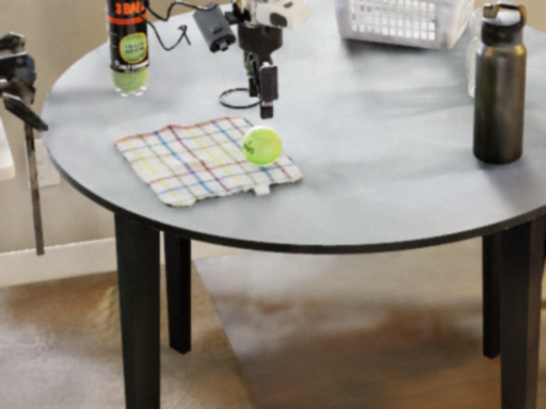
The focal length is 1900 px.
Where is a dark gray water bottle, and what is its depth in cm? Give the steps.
Pixel: (492, 71)
Edges: (474, 102), (524, 104)
Span in pixels = sqrt((524 - 474)**2 + (104 - 102)**2) = 50 px
Real span ~ 8.4 cm
Distance from the camera = focal length * real span / span in pixels = 1900 * 8.4 / 50 = 319.2 cm
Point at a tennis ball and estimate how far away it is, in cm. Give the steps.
Pixel: (266, 150)
Edges: (261, 125), (261, 165)
Span in pixels = 165 - 125 = 40 px
Real span ~ 6.9 cm
Distance from the camera = focal length * real span / span in pixels = 1900 * 6.9 / 40 = 327.8 cm
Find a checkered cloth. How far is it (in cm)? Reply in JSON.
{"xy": [213, 170], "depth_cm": 326.5}
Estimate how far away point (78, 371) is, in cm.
411.1
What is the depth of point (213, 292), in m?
4.401
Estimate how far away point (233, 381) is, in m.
4.063
